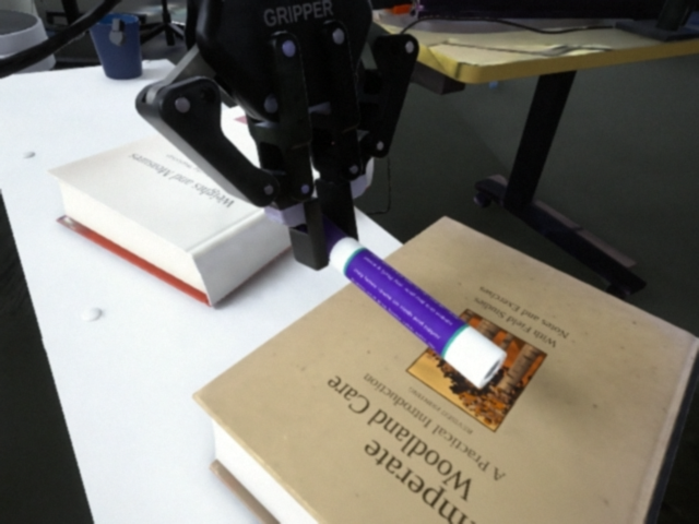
How far away from the viewer does the spot at (130, 16) sit? 73 cm
Give the depth of the purple marker at (390, 296) relative to the camera. 21 cm
Quick check: how far is the spot at (336, 36) from the spot at (496, 326)? 19 cm
What depth would a depth sensor at the camera report for the spot at (675, 37)? 63 cm
Find which of the spot at (336, 36) and the spot at (57, 326) lies farther from the camera. The spot at (57, 326)
How much distance lies between the spot at (130, 16) and the purple marker at (390, 296), point to point? 76 cm
How far off is the spot at (614, 268) from whoever took this picture? 130 cm
I need to know if the spot at (496, 326) is closer than 60 cm to the camera. Yes or no? Yes
